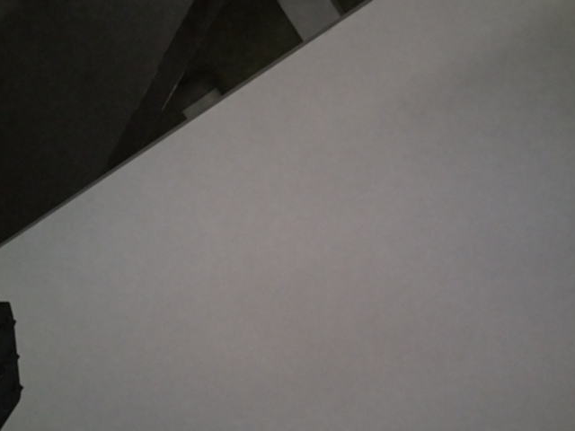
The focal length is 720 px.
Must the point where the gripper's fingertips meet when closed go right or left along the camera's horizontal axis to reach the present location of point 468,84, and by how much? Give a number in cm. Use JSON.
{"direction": "right", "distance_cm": 8.3}

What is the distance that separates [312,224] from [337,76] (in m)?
0.085

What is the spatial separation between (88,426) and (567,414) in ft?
1.039

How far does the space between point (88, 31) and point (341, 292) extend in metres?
0.433

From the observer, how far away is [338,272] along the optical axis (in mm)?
407

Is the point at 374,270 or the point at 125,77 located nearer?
the point at 374,270

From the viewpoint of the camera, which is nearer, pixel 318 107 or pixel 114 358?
pixel 318 107

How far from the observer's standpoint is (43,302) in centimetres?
46.4

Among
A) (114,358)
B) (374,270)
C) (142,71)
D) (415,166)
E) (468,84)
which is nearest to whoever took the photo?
(468,84)

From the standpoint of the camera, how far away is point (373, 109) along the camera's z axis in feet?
1.179

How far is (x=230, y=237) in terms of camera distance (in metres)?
0.411

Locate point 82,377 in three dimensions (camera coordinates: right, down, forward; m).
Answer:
(-0.139, 0.110, 0.488)

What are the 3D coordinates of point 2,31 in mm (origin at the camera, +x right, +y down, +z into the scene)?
(-287, -185, 727)

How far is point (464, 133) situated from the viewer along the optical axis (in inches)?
13.97

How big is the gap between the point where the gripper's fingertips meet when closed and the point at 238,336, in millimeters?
327

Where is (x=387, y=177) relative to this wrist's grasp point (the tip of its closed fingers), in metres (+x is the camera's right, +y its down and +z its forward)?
(0.049, -0.042, 0.253)

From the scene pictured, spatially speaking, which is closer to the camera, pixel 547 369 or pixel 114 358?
pixel 547 369

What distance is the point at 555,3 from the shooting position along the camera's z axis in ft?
1.048

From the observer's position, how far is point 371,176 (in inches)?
14.79

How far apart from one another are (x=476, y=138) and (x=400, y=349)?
0.136m

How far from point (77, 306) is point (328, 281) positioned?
0.543 feet

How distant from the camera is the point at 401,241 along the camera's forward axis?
0.389 metres

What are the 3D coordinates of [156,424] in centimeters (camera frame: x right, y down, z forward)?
(-8.9, 14.2, 49.3)

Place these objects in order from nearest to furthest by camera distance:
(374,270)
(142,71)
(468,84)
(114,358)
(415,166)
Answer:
(468,84)
(415,166)
(374,270)
(114,358)
(142,71)

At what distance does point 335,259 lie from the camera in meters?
0.403

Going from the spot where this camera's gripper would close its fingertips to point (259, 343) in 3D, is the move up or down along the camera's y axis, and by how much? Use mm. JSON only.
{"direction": "down", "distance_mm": 56}

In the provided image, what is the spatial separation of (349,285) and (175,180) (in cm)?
11.4
